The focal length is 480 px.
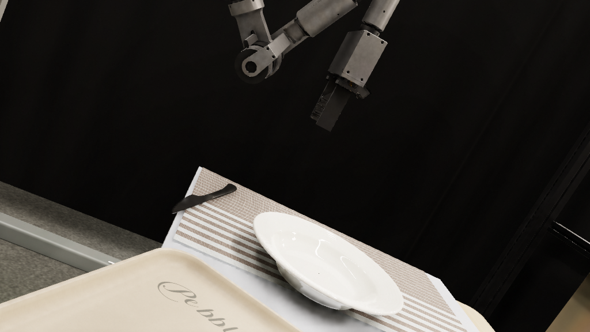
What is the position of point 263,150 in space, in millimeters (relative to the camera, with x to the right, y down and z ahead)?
(-109, -53, 1658)

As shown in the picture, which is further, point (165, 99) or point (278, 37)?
point (165, 99)

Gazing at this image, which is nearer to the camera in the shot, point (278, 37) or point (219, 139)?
point (278, 37)

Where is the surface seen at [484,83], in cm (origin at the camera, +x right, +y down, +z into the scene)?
(65.9, -28.6, 166.6)

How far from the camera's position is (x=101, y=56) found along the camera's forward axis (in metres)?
1.515

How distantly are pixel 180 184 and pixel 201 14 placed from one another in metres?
0.575

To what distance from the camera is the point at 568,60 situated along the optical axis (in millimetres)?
1715

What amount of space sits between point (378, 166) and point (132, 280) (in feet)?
4.444

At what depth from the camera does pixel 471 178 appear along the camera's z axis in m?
1.783

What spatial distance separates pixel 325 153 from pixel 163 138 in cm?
55.4

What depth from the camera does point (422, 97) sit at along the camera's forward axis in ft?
5.373

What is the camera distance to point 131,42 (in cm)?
151.3

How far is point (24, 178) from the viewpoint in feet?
5.187

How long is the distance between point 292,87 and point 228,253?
44.30 inches

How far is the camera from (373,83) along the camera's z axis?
1632mm

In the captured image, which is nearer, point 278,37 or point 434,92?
point 278,37

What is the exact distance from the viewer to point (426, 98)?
164.1cm
